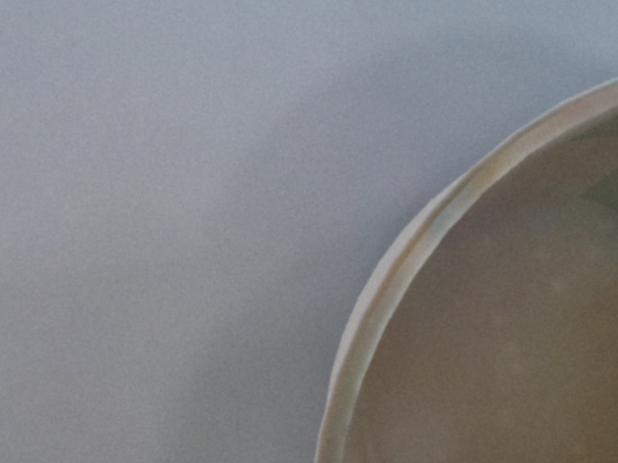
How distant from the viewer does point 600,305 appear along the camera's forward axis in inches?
6.29

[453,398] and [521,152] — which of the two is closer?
[521,152]

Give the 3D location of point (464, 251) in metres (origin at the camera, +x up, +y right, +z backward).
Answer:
(-0.004, 0.028, -0.147)

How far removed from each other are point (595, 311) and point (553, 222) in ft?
0.072

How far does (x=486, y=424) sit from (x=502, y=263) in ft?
0.105

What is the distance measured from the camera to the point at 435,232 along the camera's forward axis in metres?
0.099

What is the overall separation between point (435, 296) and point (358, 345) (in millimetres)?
51

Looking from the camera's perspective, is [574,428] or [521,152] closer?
[521,152]

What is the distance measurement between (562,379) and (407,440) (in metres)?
0.035

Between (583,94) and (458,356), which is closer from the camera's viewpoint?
(583,94)

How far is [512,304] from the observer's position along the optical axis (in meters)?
0.153

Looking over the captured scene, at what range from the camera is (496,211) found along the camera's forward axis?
147 mm

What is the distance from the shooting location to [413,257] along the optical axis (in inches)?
3.88

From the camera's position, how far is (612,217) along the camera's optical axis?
0.156 metres

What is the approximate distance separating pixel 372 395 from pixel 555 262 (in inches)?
1.73

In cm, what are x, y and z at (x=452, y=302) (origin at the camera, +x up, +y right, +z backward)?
(-1.3, 2.7, -14.8)

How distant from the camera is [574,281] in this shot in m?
0.157

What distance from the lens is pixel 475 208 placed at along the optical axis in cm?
14.2

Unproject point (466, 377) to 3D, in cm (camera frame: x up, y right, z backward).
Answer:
(-2.8, 3.0, -15.3)

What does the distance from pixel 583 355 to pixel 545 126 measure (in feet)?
0.247

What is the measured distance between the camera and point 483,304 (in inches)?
5.94
